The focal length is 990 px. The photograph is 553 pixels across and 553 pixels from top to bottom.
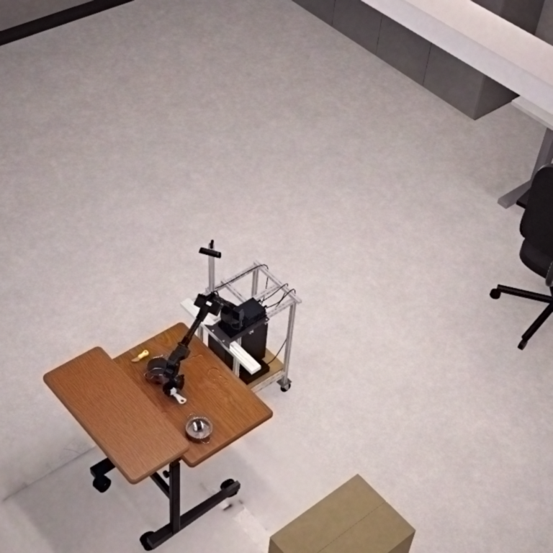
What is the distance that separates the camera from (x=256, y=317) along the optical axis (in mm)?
4168

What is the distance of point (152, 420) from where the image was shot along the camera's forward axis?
3.693 meters

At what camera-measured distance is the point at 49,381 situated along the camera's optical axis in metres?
3.785

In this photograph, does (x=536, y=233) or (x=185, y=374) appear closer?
(x=185, y=374)

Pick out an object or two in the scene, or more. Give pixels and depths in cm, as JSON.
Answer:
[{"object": "shallow pot", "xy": [191, 433], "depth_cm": 381.6}]

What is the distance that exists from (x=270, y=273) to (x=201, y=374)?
62.5cm

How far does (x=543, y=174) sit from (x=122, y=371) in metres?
2.065

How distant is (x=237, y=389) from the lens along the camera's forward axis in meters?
3.985

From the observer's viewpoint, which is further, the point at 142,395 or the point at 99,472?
the point at 99,472

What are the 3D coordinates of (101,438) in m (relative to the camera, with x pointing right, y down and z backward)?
(-0.639, 0.589, -3.620)

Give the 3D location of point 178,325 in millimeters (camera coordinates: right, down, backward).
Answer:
(-413, 209, -4203)

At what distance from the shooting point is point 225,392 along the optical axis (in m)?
3.970

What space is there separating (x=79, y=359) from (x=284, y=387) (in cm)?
118.3

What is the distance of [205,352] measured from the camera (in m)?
4.109

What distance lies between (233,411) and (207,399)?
0.119 m

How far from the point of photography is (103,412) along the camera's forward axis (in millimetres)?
3701

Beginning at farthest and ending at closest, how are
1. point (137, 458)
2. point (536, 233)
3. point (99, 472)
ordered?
1. point (536, 233)
2. point (99, 472)
3. point (137, 458)

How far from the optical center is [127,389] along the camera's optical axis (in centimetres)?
378.4
